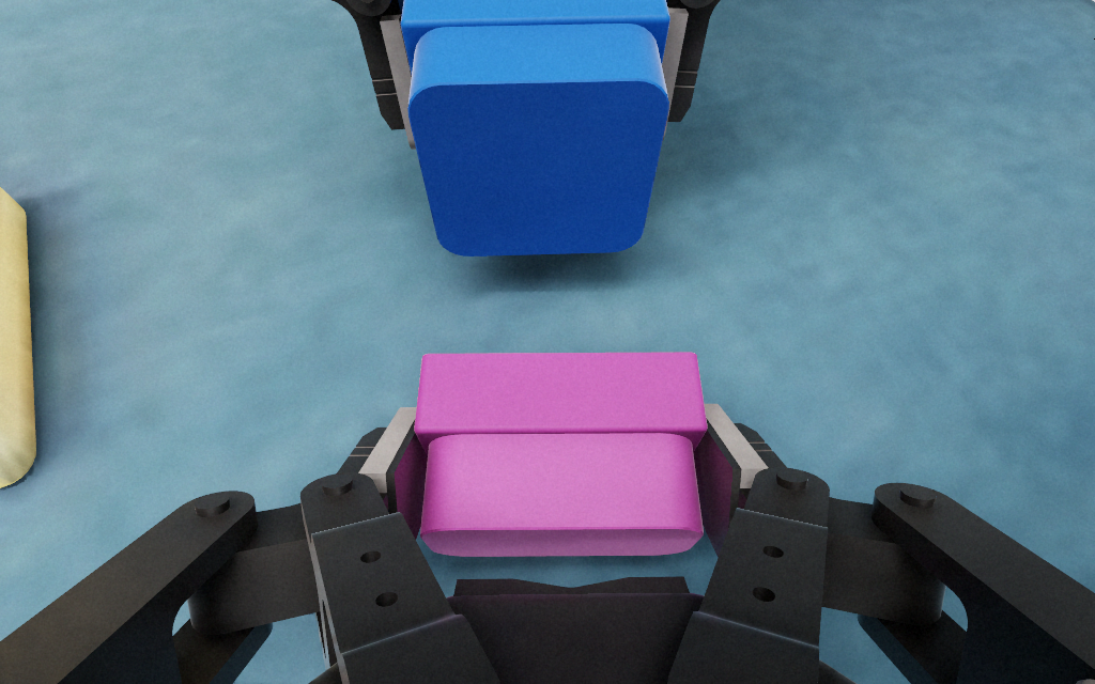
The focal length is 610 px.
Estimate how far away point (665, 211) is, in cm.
22.0
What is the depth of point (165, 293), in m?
0.200
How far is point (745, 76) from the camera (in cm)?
25.9
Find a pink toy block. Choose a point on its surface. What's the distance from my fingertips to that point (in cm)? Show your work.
Where the fingertips would meet: at (558, 444), depth ≈ 14.8 cm
Pink toy block: at (611, 414), depth ≈ 12.9 cm
Ahead = object depth - fingertip depth = 12.9 - 14.8 = -1.9 cm
Right of the fingertips ≈ 1.1 cm
Down from the fingertips ≈ -1.0 cm
Straight-line distance = √(ahead² + right² + down²) = √((-1.9)² + 1.1² + (-1.0)²) = 2.4 cm
